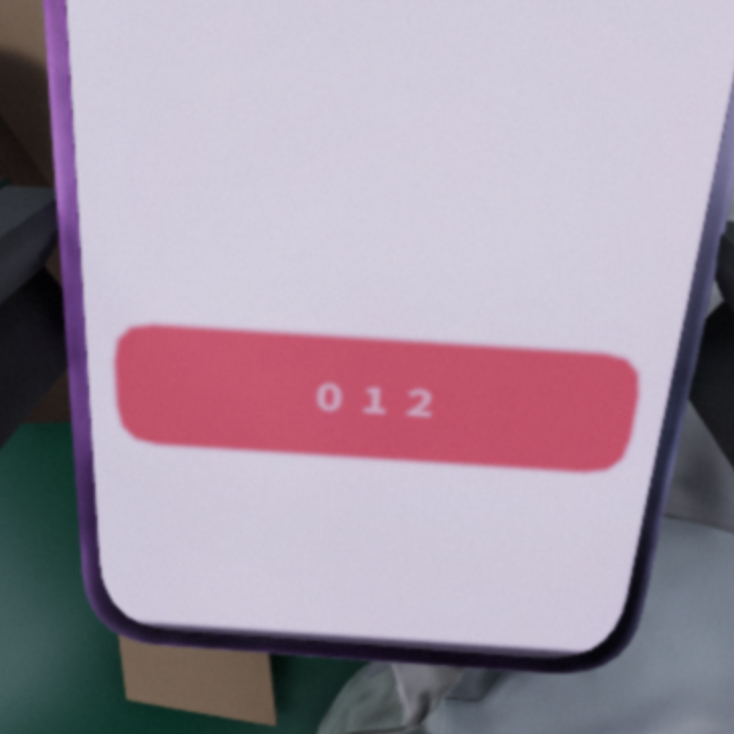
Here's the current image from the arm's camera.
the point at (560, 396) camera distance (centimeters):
10.1
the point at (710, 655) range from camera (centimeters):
23.7
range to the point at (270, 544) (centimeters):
10.8
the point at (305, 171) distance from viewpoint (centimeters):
9.4
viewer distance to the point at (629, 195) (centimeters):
9.4
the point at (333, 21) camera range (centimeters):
9.0
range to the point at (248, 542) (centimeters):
10.8
